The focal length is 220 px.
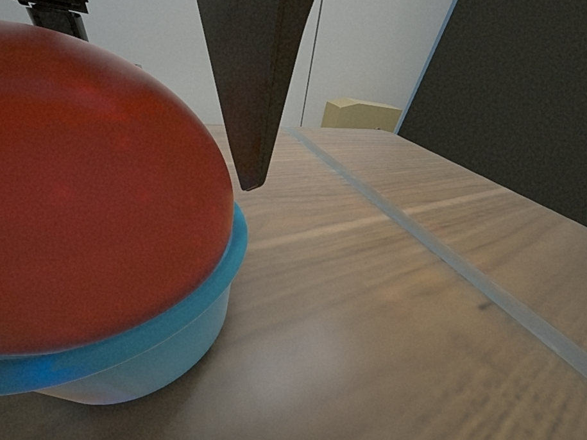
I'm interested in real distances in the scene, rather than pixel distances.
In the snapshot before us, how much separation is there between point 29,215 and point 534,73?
5.284ft

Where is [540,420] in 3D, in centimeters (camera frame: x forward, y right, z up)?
(7.8, 9.4, -7.6)

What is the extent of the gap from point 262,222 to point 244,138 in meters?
0.085

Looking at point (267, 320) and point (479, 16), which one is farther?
point (479, 16)

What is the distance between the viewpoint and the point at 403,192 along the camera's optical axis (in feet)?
0.711

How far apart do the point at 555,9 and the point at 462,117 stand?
0.454m

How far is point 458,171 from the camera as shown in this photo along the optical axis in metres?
0.298

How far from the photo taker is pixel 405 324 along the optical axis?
101 millimetres

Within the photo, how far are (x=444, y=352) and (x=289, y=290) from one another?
0.074m

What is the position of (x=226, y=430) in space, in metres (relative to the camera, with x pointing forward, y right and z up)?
(0.064, -0.020, -0.063)

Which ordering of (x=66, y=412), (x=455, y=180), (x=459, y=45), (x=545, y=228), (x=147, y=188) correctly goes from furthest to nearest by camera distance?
(x=459, y=45), (x=455, y=180), (x=545, y=228), (x=66, y=412), (x=147, y=188)

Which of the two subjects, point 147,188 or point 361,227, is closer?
point 147,188

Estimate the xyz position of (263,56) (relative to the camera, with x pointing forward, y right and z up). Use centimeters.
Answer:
(4.8, -0.6, 3.4)

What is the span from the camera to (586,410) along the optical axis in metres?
0.083

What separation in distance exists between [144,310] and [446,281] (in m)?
0.149

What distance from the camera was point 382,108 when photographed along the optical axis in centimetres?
128.5

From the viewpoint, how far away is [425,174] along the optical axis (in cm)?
26.6

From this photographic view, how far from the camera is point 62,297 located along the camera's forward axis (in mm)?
32

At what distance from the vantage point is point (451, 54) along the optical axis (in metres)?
1.256

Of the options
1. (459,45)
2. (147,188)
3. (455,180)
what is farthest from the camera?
(459,45)

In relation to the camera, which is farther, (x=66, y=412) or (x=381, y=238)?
(x=381, y=238)

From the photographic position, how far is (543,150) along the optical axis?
3.276ft

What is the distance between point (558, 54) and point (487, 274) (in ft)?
4.765
